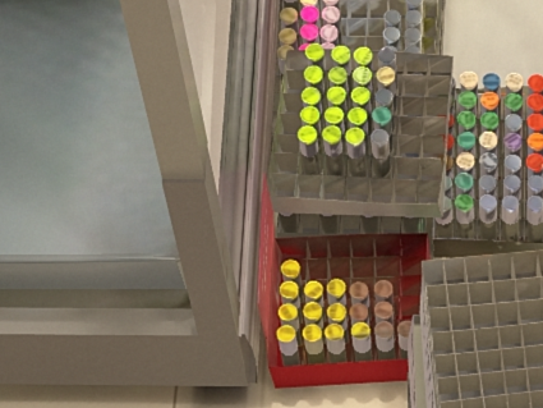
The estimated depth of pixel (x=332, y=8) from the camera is 2.51 meters.
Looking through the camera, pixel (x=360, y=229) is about 2.46 meters away.
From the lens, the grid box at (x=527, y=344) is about 2.22 meters away.
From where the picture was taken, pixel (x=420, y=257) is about 2.43 meters away.
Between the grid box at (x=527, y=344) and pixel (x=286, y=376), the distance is 0.26 meters.
